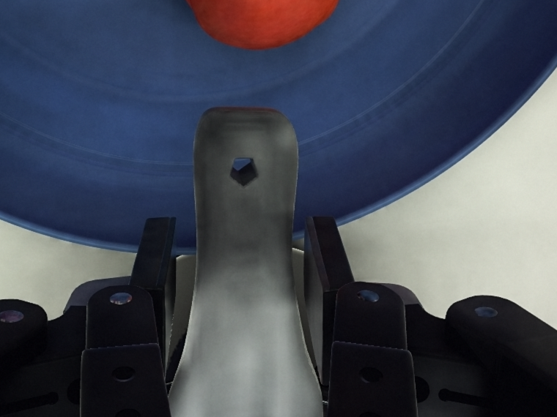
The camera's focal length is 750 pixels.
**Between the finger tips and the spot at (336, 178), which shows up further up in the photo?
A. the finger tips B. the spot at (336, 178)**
B

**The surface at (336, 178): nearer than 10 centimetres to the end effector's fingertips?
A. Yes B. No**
A

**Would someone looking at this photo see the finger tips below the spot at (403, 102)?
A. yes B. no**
A

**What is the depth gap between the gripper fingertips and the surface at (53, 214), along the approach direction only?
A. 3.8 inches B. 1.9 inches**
B

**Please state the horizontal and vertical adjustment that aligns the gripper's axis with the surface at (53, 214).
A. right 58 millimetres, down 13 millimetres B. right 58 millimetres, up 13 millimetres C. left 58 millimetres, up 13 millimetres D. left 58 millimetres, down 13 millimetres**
D

